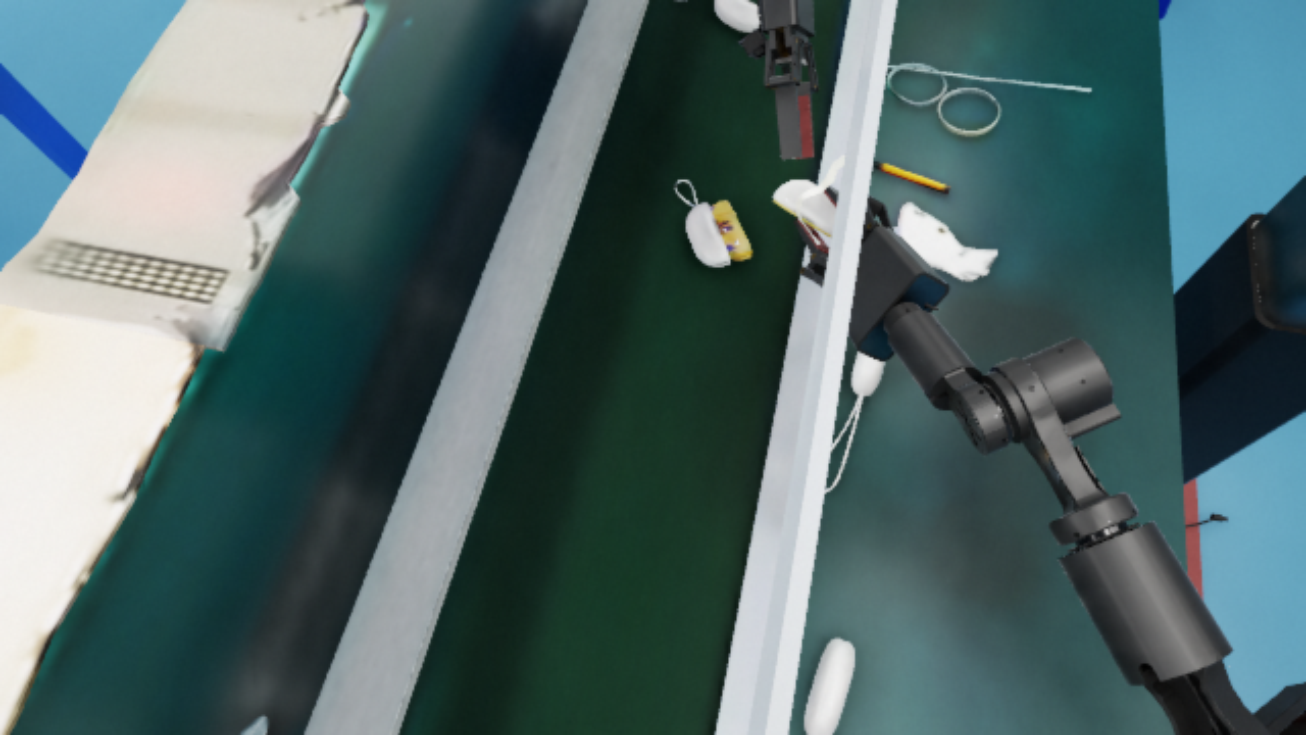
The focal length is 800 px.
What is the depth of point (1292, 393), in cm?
97.1
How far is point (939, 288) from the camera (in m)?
0.74
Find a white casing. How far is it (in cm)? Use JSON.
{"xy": [823, 717], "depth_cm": 73.4}
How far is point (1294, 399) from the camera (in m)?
0.98
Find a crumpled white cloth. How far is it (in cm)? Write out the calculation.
Location: (919, 229)
Opposite edges: (898, 222), (988, 271)
Span in the image = √((988 − 898)² + (271 − 222)²) = 102 px
Actual span ≈ 12.3 cm
Distance = focal length × actual span ÷ span in the image = 800 × 12.3 ÷ 102 = 96.5 cm
